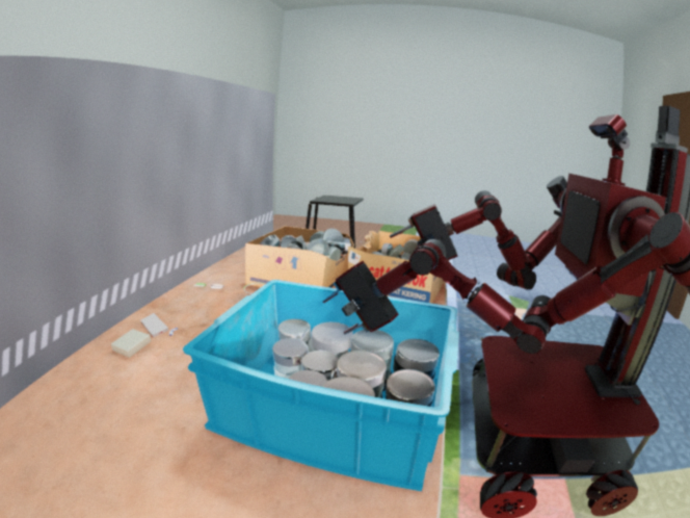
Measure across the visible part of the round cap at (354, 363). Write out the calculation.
Physical span ≈ 11.6 cm
Edges: (338, 359), (385, 373)
Apparent span = √((385 - 338)² + (373 - 359)²) = 49 px
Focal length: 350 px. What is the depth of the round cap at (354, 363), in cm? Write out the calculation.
Depth = focal length · physical span / apparent span = 350 · 11.6 / 49 = 82.9 cm
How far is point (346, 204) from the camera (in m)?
2.487
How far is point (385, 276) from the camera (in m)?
0.797
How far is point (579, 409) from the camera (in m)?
0.880
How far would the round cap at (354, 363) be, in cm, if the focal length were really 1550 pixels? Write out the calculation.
Depth = focal length · physical span / apparent span = 1550 · 11.6 / 49 = 366.9 cm
